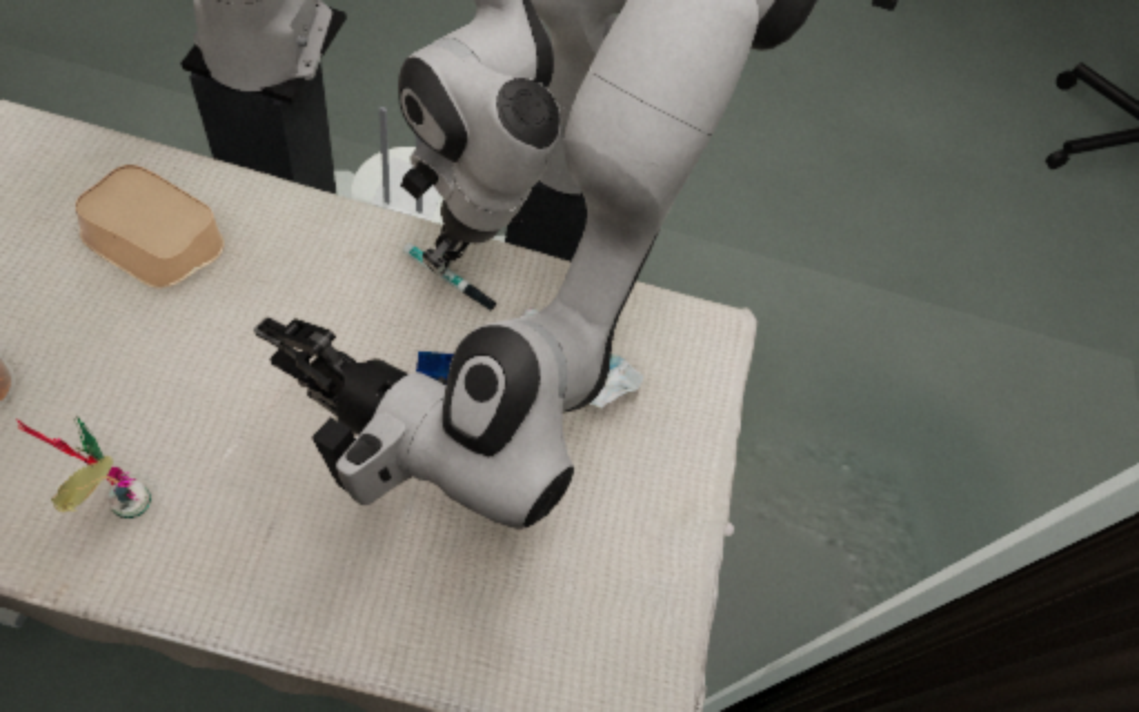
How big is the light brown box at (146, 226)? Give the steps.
Actual span ≈ 17.0 cm
Endpoints: (87, 190), (208, 264)
Span in the image = sqrt((208 - 87)^2 + (264 - 190)^2) = 142 px
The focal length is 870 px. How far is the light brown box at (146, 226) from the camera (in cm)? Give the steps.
Distance from the camera = focal length * actual span / span in the image = 870 * 17.0 / 142 = 104.2 cm
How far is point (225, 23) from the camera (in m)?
1.190
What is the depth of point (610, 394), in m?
1.071
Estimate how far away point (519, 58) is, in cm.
90.6
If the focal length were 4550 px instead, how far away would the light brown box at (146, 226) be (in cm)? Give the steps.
Distance from the camera = focal length * actual span / span in the image = 4550 * 17.0 / 142 = 544.7 cm
